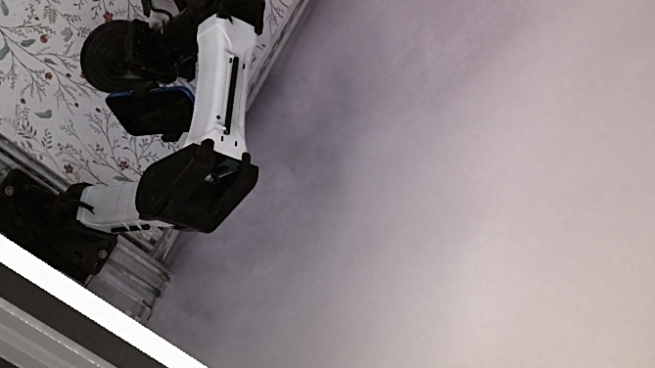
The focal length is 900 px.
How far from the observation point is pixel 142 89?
1.131 m

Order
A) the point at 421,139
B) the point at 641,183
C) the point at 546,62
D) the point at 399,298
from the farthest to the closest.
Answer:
the point at 421,139 > the point at 546,62 > the point at 399,298 > the point at 641,183

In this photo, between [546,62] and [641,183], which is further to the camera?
[546,62]

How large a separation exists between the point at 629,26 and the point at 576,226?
278mm

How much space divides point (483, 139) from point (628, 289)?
1.088ft

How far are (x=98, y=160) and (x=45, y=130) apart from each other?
0.318 ft

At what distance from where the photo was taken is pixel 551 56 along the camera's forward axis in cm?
113.9

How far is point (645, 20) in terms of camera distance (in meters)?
1.058

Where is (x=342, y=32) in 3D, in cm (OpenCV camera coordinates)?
(2.6, -26.6, 158.6)

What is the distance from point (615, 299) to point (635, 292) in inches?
0.81

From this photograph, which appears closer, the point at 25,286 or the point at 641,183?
the point at 25,286

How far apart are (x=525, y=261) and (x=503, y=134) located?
8.14 inches

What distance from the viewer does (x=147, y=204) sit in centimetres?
103.5

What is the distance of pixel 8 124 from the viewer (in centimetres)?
132.3

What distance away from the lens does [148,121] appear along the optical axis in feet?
3.872

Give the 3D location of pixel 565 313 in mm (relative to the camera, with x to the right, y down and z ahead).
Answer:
(229, 125, 887)

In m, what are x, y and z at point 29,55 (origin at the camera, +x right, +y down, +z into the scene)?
(-0.451, -0.195, 1.346)

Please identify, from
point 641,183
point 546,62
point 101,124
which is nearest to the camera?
point 641,183

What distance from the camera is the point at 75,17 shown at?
4.572ft

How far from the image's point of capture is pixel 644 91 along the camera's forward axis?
99.1 centimetres

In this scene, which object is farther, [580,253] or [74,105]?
[74,105]

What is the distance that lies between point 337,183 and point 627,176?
0.473 m

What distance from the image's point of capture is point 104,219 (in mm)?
1175
